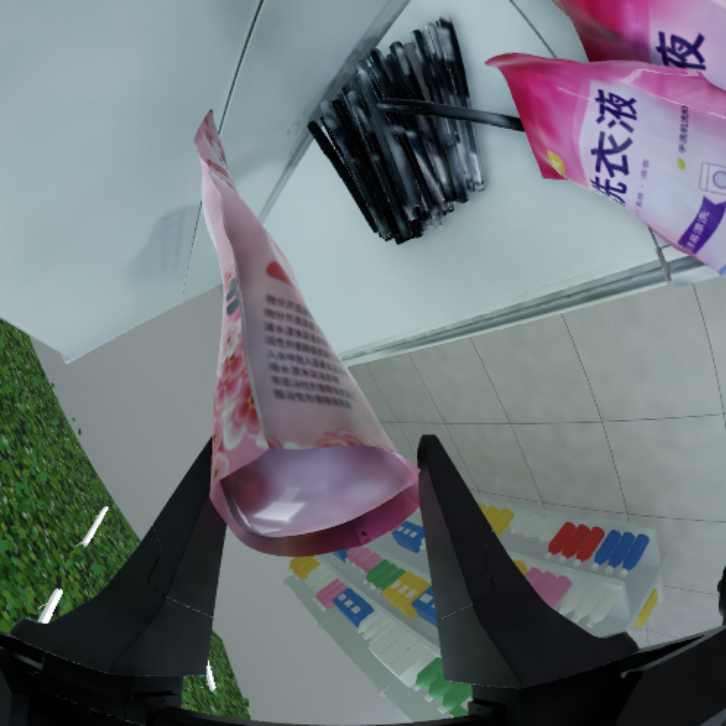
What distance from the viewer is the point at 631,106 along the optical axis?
0.14m

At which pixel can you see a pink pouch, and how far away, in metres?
(267, 444), 0.076 metres

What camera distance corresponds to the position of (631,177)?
0.17 metres

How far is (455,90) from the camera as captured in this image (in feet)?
0.86

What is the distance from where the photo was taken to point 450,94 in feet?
0.89

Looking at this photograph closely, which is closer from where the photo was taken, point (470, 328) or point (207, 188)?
point (207, 188)

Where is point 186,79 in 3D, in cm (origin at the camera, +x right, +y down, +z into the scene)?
(-12.7, -20.6, 22.7)

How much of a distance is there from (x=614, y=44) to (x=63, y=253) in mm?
505

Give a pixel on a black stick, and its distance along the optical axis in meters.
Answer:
(371,138), 0.330 meters

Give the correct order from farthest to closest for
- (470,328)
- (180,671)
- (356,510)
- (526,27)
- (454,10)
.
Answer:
(470,328) > (454,10) > (526,27) > (356,510) > (180,671)

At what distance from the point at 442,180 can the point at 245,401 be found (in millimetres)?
293

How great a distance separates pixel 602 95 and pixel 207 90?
0.909 feet

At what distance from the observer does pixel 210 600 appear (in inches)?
3.81

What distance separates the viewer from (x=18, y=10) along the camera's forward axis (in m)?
0.09

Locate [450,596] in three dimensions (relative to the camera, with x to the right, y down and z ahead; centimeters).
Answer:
(2.2, 5.9, 9.0)

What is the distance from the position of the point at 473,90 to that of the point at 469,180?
76mm

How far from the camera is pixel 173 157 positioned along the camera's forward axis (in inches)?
12.65

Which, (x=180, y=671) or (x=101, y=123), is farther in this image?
(x=101, y=123)

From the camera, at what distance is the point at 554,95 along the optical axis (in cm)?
16.6
